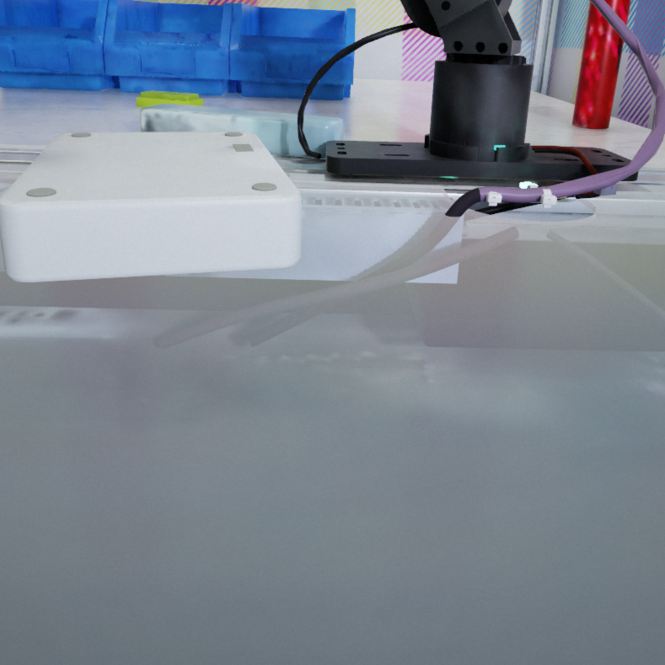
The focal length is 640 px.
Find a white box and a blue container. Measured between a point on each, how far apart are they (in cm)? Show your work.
White box: pixel (91, 189), depth ≈ 24.0 cm
Blue container: pixel (185, 39), depth ≈ 77.4 cm
Difference in the image plane ≈ 24.5 cm
Depth difference = 77.4 - 24.0 = 53.4 cm
Total distance = √(difference in the image plane² + depth difference²) = √(24.5² + 53.4²) = 58.8 cm
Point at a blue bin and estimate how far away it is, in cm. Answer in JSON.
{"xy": [74, 45], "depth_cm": 77.0}
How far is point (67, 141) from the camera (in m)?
0.33
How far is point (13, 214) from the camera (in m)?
0.22
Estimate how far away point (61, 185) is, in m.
0.24
